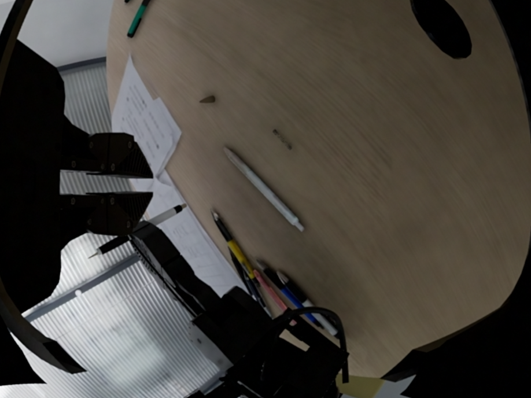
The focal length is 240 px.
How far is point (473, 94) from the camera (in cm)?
10.2
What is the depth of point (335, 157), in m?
0.205
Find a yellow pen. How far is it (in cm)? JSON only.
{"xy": [238, 256], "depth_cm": 36.0}
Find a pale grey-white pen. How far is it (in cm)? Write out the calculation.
Position in the image: (249, 172)
Edge pixels: (223, 146), (303, 230)
Apparent size = sqrt((303 - 223)^2 + (230 - 146)^2) = 116 px
Physical size ≈ 13.7 cm
Distance = focal length * physical size / apparent size = 240 * 13.7 / 116 = 28.3 cm
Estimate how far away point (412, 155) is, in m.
0.154
